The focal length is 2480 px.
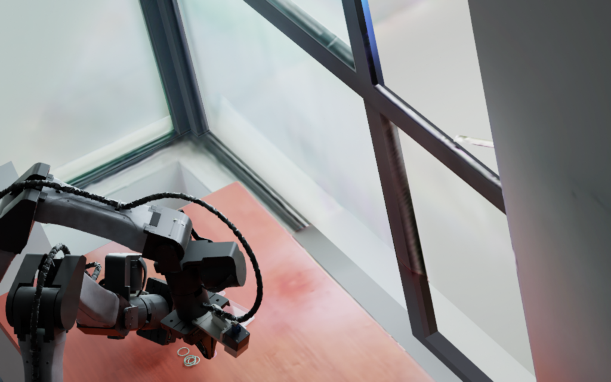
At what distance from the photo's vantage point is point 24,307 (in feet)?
12.14

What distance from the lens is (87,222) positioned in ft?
12.70

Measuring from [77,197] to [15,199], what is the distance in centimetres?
9.8

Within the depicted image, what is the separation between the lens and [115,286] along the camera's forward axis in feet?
13.09

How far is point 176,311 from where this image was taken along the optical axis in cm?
398.0

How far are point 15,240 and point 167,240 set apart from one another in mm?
244

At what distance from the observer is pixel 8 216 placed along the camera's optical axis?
12.679 feet

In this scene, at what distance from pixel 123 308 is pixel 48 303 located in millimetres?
273

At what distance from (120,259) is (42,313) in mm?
318

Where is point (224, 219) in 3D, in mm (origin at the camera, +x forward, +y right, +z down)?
(3808, -124, 45)

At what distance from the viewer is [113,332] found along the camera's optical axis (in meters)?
3.93

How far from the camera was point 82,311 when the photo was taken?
12.607 feet

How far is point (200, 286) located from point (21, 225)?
303 millimetres

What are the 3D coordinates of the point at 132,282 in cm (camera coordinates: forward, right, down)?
(400.6, -28.0, 14.8)

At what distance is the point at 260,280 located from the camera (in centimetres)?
384.0

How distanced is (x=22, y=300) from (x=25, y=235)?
0.20 m

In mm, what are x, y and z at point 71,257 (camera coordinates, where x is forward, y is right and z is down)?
(3745, -353, 101)

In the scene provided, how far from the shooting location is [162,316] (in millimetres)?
4068
